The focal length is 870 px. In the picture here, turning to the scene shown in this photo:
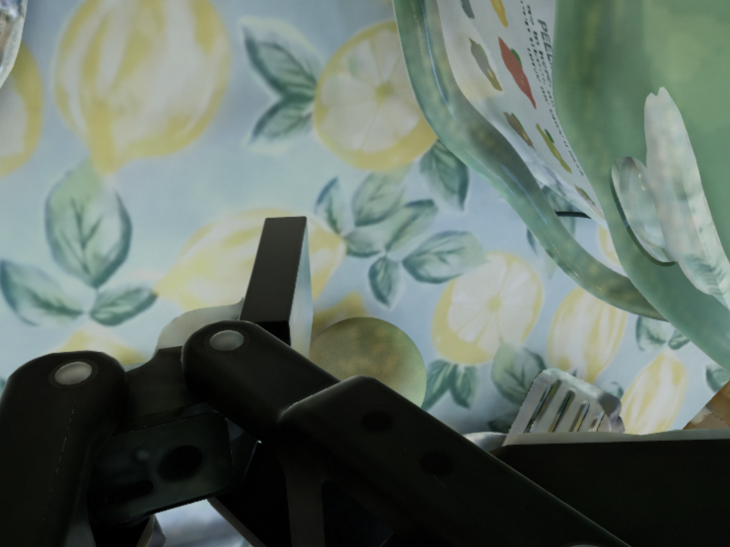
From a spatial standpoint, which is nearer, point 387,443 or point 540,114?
point 387,443

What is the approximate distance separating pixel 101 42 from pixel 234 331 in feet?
0.916

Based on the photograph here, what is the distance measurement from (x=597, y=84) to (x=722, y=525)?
161 mm

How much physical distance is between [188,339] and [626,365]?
525 mm

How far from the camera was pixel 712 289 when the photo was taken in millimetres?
267

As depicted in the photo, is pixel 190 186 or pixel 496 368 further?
pixel 496 368

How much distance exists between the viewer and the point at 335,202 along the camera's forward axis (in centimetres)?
43.9

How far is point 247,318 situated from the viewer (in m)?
0.123

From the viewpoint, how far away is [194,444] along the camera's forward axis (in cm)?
11.2

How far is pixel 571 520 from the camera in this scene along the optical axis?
7.8cm

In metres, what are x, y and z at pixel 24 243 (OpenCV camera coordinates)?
(-0.145, -0.012, 0.379)

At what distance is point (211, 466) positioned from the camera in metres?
0.115

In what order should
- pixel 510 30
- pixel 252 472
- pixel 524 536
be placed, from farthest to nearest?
pixel 510 30
pixel 252 472
pixel 524 536

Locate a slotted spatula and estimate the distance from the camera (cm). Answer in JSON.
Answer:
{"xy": [552, 398], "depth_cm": 53.3}

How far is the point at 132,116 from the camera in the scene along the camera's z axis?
378 millimetres

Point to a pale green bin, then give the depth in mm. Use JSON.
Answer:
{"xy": [678, 197], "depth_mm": 242}

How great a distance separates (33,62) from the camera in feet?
1.155

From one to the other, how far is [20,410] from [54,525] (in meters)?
0.022

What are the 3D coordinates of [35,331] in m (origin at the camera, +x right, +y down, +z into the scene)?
(-0.147, 0.026, 0.396)
